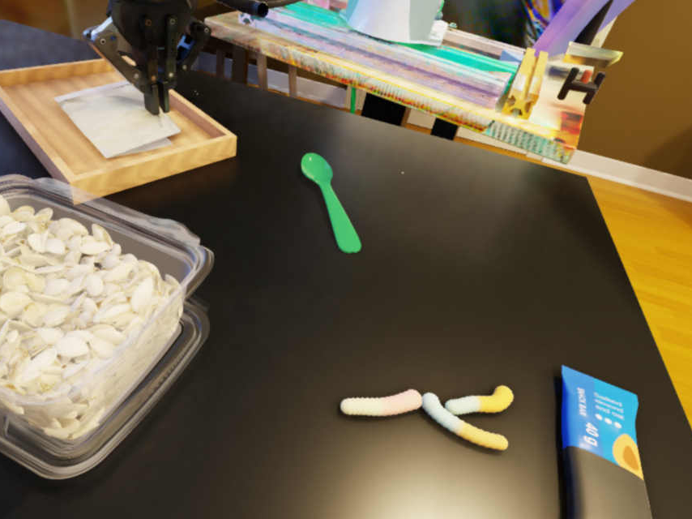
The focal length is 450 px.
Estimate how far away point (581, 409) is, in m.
0.298
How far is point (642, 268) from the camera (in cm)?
171.7
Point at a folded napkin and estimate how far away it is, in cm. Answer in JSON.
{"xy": [96, 111], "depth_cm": 50.5}
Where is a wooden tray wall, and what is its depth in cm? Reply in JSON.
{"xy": [96, 64], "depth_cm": 61.5}
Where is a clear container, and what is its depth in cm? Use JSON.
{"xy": [121, 220], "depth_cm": 30.2}
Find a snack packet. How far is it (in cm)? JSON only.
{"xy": [591, 416], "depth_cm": 29.4}
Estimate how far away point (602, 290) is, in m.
0.421
